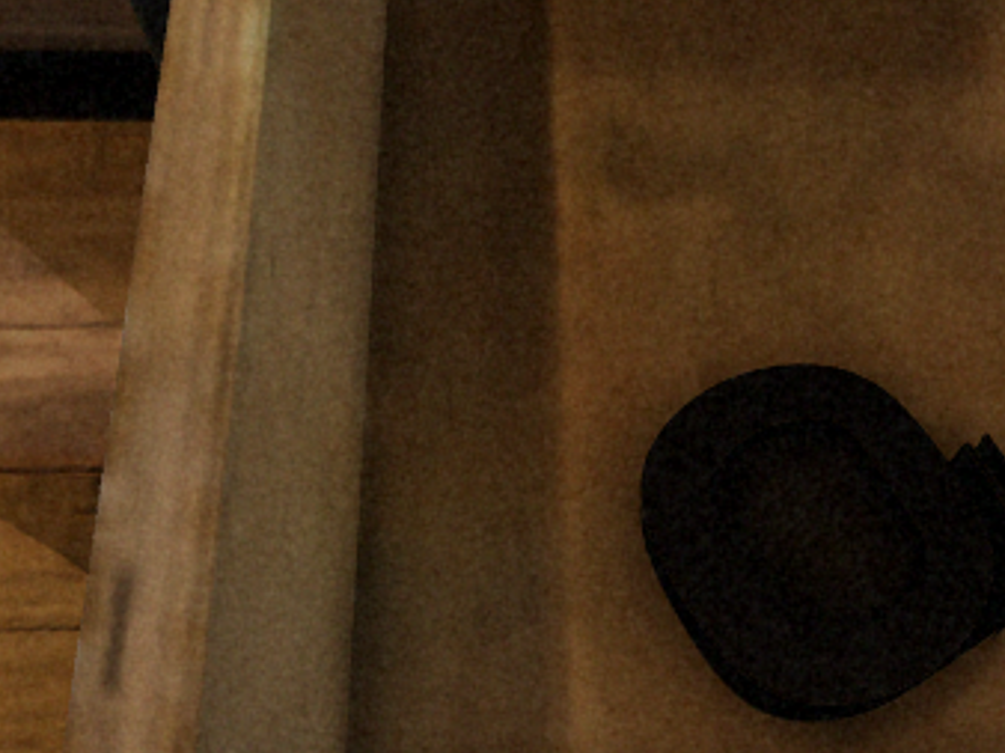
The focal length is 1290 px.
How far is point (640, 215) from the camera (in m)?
0.27
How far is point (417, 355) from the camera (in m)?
0.25
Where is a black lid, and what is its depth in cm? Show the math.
Position in the image: (786, 528)
Edges: (738, 375), (930, 678)
Apparent size = sqrt((930 - 738)^2 + (678 - 375)^2) = 359 px
Real size ≈ 6.4 cm
Depth = focal length * real size / apparent size = 1290 * 6.4 / 359 = 23.0 cm
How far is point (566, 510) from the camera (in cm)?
23.7
